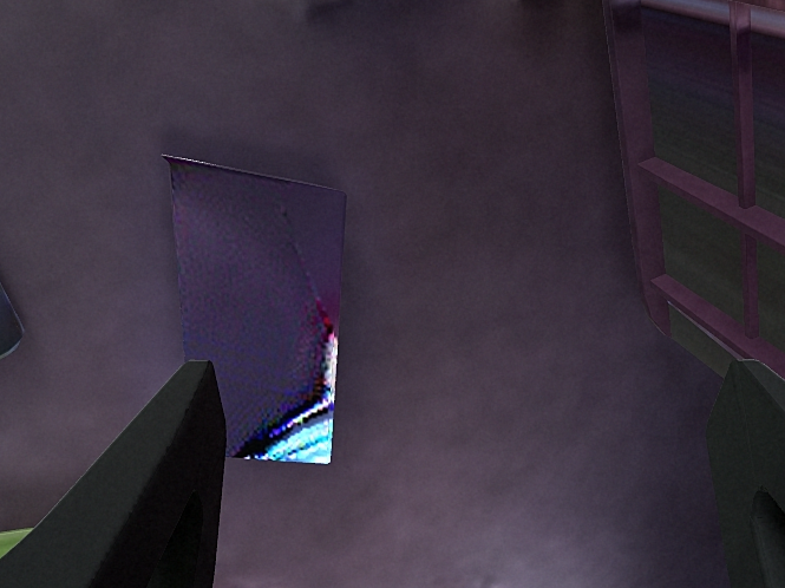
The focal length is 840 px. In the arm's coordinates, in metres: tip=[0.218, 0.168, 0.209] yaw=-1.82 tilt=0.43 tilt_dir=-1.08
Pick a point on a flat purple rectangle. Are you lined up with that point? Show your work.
Flat purple rectangle: pixel (263, 341)
Going straight down, the gripper lands at: (249, 102)
Gap right in the image ≈ -0.004 m
Gap up in the image ≈ -0.068 m
Image right, in the arm's axes = (cos(yaw), sin(yaw)) = (cos(-1.82), sin(-1.82)) = (-0.247, -0.969)
Image up, in the arm's axes = (-sin(yaw), cos(yaw)) = (0.969, -0.247)
Move = gap right * image right + gap up * image up = -0.004 * (-0.247, -0.969) + (-0.068) * (0.969, -0.247) = (-0.065, 0.021) m
Target = tip + move = (0.218, 0.168) + (-0.065, 0.021) = (0.153, 0.189) m
Distance to move = sqrt((-0.065)^2 + 0.021^2) = 0.068 m
Lined up (within 0.02 m)? 0.068 >= 0.02, so no
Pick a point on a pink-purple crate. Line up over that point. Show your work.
Pink-purple crate: pixel (625, 40)
Going straight down, the gripper lands at: (249, 102)
Gap right in the image ≈ 0.103 m
Gap up in the image ≈ 0.015 m
Image right, in the arm's axes = (cos(yaw), sin(yaw)) = (cos(-1.82), sin(-1.82)) = (-0.247, -0.969)
Image up, in the arm's axes = (-sin(yaw), cos(yaw)) = (0.969, -0.247)
Move = gap right * image right + gap up * image up = 0.103 * (-0.247, -0.969) + 0.015 * (0.969, -0.247) = (-0.011, -0.104) m
Target = tip + move = (0.218, 0.168) + (-0.011, -0.104) = (0.207, 0.064) m
Distance to move = sqrt((-0.011)^2 + (-0.104)^2) = 0.105 m
Lined up before the move (within 0.02 m)? 0.105 >= 0.02, so no
